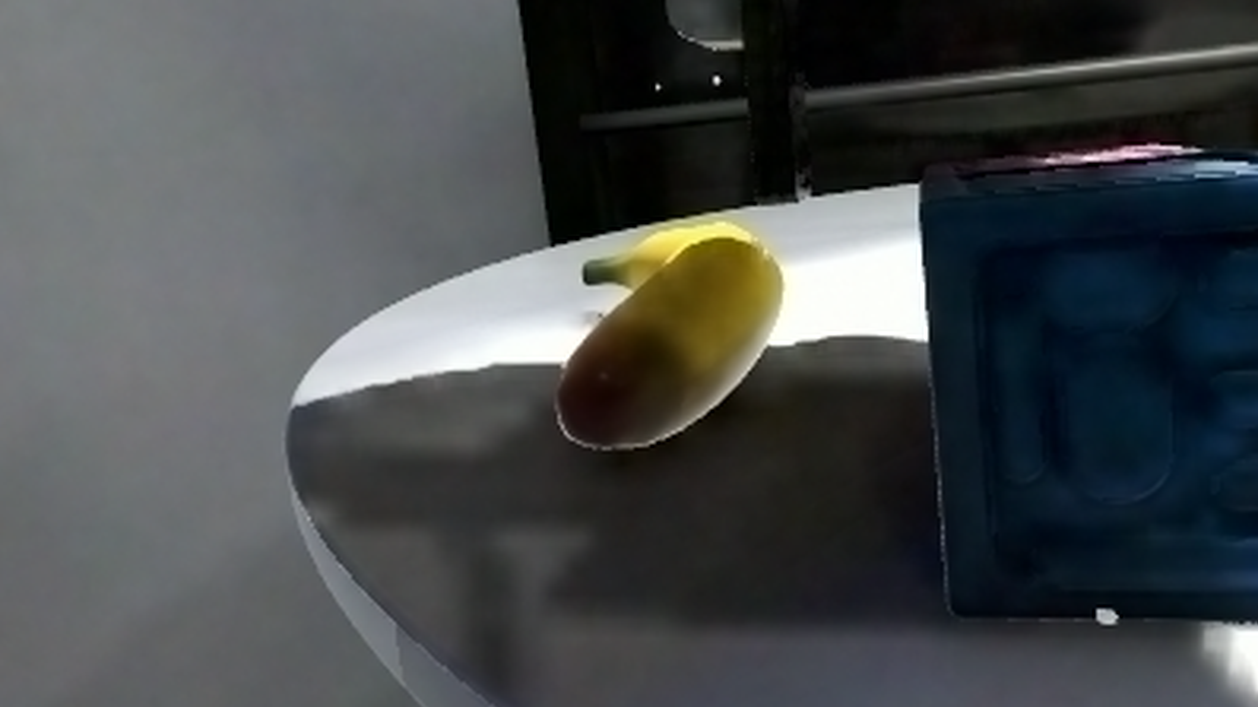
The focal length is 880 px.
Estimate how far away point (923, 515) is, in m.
0.143
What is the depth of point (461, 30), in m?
1.026
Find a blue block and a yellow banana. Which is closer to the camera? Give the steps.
Blue block: at (1148, 356), depth ≈ 10.3 cm
Yellow banana: at (673, 366), depth ≈ 17.6 cm
Comparison: 10.3 < 17.6
Closer to the camera: blue block
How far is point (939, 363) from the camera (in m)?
0.107
